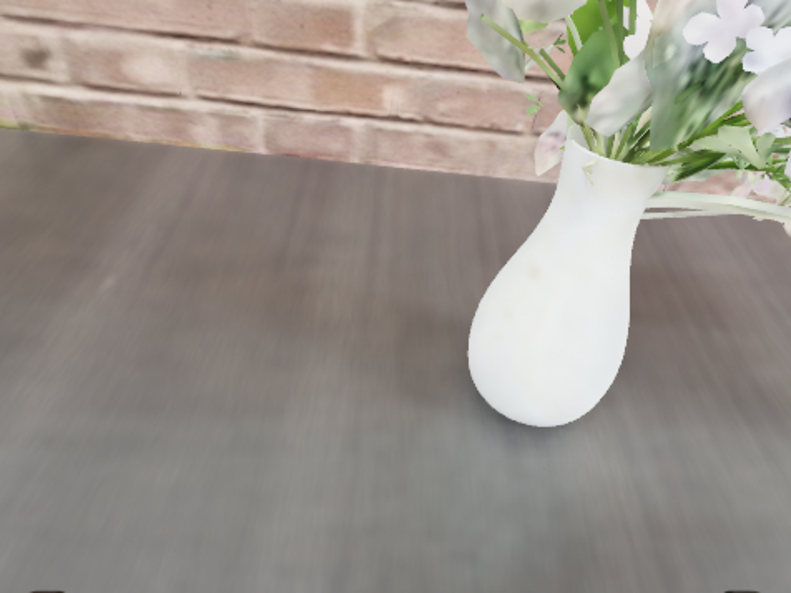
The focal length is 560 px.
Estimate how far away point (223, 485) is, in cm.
34.7
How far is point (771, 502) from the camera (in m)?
0.38
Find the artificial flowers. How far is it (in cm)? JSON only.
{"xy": [702, 37], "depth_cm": 19.4}
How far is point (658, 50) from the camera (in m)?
0.20
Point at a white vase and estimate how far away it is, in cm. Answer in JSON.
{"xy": [565, 352], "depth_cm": 33.9}
